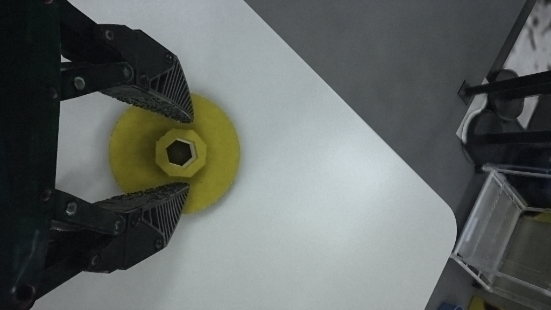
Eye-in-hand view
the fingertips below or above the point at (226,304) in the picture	above
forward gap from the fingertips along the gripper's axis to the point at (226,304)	1.3 inches
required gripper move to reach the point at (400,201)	7.2 inches to the right, 1.9 inches down, 4.9 inches forward
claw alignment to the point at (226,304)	0.8 inches to the right, 4.8 inches down
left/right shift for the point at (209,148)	0.5 inches to the right
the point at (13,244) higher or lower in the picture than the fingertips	lower
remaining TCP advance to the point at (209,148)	0.4 inches
